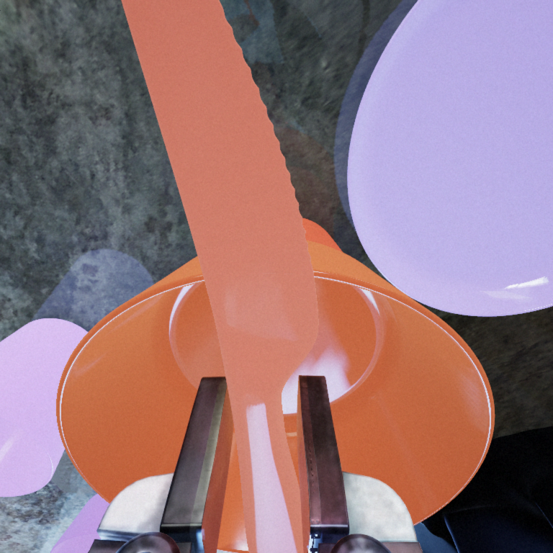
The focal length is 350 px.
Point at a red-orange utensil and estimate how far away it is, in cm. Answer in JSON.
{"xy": [199, 113], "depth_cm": 5.4}
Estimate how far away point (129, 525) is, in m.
0.062
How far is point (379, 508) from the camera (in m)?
0.065
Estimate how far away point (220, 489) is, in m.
0.079
